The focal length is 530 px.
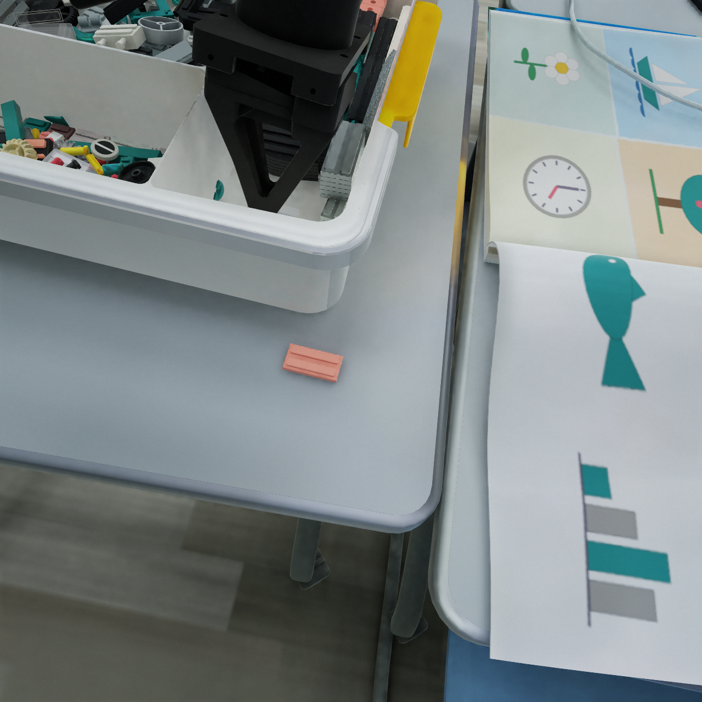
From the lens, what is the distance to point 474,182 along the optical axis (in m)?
0.403

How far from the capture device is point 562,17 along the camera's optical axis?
0.478 m

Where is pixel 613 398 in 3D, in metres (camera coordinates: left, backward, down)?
(-0.144, -0.292, 0.026)

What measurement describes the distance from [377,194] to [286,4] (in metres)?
0.089

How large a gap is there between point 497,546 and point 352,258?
0.523 feet

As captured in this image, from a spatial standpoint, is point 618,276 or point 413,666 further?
point 413,666

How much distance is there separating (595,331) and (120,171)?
0.958ft

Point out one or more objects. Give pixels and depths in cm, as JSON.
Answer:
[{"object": "white cable", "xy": [607, 57], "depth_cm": 42.5}, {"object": "teal bar", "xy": [16, 131], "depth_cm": 33.0}]

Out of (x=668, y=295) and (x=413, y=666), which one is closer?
(x=668, y=295)

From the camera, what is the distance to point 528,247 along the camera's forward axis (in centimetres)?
32.0

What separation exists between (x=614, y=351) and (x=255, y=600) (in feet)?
2.311

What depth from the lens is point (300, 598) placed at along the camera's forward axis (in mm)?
817

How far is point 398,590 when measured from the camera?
0.831m

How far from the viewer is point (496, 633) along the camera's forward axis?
24.8 cm

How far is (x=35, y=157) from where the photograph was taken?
1.034ft

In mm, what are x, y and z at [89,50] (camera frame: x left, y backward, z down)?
(151, -308, -173)

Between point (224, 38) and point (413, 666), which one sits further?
point (413, 666)

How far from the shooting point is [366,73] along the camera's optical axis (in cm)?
37.7
